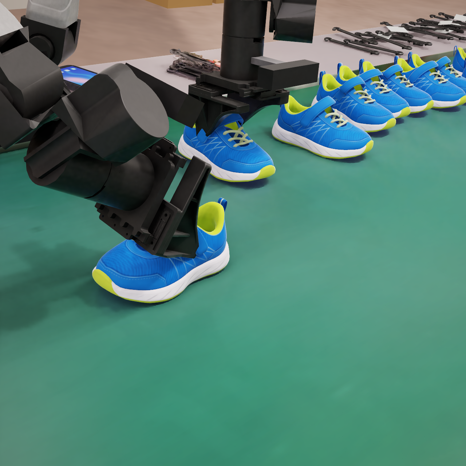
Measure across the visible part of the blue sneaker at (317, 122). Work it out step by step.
Physical size ≈ 16.0 cm
Edge pixels: (280, 109), (373, 144)
Size in the image = √((373 − 280)² + (144 − 109)²) = 99 px
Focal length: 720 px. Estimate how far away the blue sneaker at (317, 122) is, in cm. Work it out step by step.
Depth = focal length × physical size ÷ size in the image = 720 × 16.0 ÷ 99 = 116.4 cm
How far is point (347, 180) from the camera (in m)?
1.072
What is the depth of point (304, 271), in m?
0.831
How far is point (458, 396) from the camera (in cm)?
66.7
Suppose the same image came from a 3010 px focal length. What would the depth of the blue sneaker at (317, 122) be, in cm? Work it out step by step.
Depth = focal length × physical size ÷ size in the image = 3010 × 16.0 ÷ 99 = 486.5 cm
